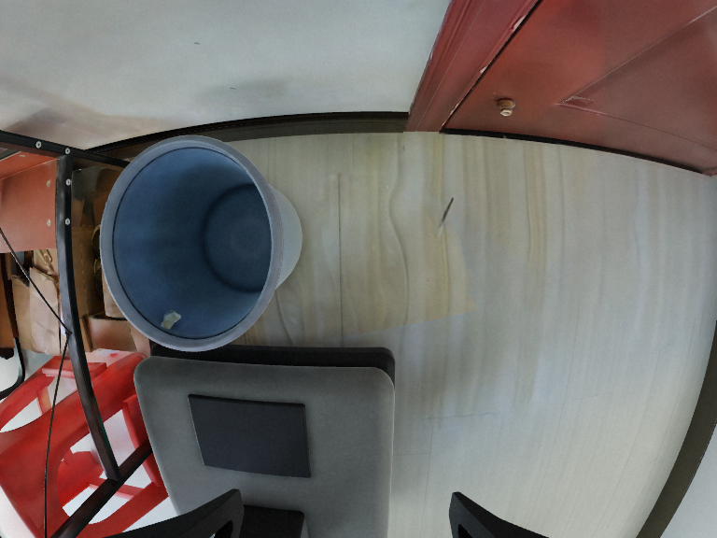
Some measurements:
Order point (x=30, y=382) and point (x=197, y=162) by distance to the camera: which is closest?

point (x=197, y=162)

Point (x=309, y=426) and the narrow carton at pixel (x=22, y=296): which is further from the camera?

narrow carton at pixel (x=22, y=296)

Give me the range from the camera to point (x=377, y=444). Answer in centimetres. Roughly is fine. Just the number.

49

If you stretched a string from point (x=30, y=382) straight to point (x=93, y=527), how long would it be in centimetres? Roughly is fine. Just the number.

40

Point (x=317, y=526): more than 20 cm from the lens or not? Yes or no?

Yes.

